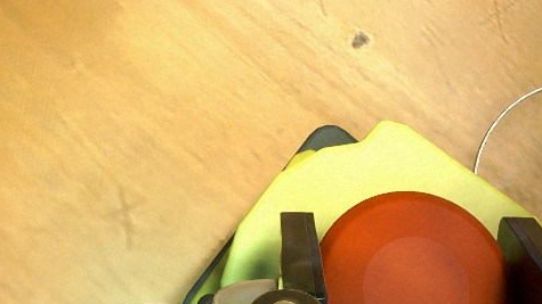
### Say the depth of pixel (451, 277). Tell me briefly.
It's about 15.8 cm away.

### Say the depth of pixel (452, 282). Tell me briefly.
It's about 15.8 cm away.

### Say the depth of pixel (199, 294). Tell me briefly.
It's about 21.4 cm away.

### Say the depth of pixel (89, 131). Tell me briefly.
It's about 27.6 cm away.

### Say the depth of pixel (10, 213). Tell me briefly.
It's about 26.9 cm away.

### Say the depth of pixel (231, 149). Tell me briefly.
It's about 27.7 cm away.

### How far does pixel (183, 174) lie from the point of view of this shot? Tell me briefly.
Somewhere near 27.4 cm.

